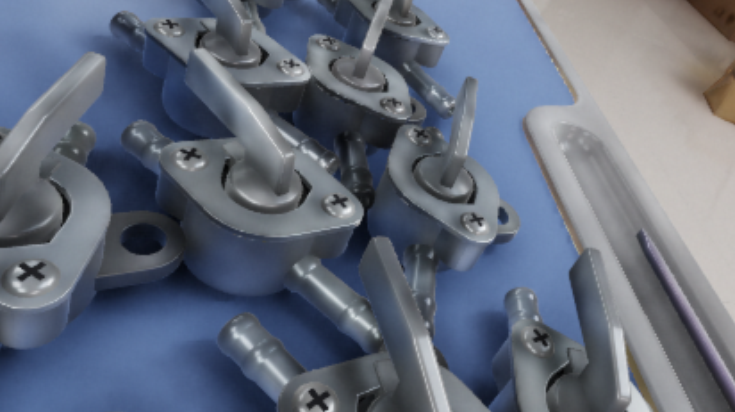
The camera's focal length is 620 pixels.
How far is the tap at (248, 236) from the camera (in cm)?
9.4
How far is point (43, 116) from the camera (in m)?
0.073
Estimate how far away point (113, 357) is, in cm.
8.1
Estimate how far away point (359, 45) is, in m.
0.155
